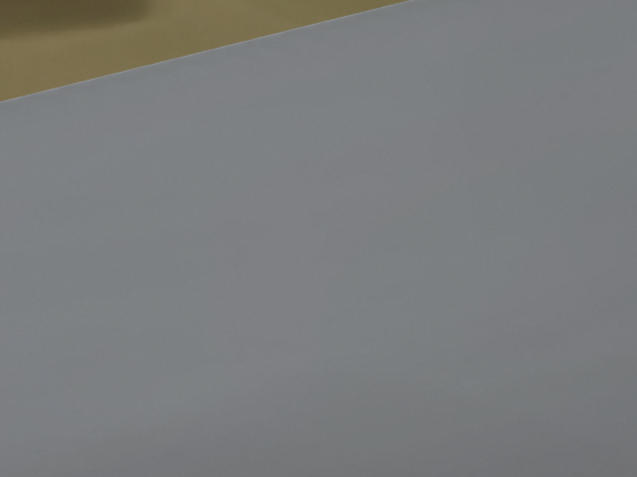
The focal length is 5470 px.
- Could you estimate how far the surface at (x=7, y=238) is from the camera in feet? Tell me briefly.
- The surface at (x=7, y=238) sits about 5.4 feet away.
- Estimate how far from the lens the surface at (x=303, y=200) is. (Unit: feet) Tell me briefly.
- The depth is 5.4 feet.
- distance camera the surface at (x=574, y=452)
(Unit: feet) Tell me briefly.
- 5.1 feet.
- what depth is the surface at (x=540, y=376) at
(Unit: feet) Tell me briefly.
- Around 5.2 feet.
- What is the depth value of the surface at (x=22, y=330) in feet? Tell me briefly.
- Estimated at 5.3 feet.
